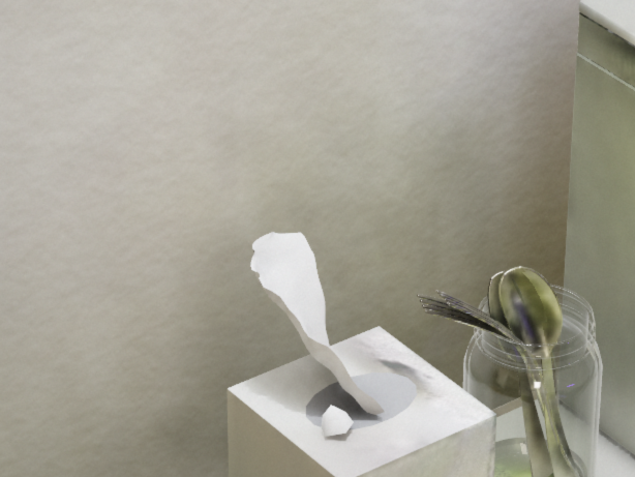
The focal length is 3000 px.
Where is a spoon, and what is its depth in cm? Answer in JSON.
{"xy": [536, 295], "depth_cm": 177.8}
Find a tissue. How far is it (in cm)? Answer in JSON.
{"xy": [276, 265], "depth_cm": 173.5}
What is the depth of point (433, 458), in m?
1.695
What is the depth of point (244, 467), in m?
1.738
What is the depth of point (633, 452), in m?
1.898
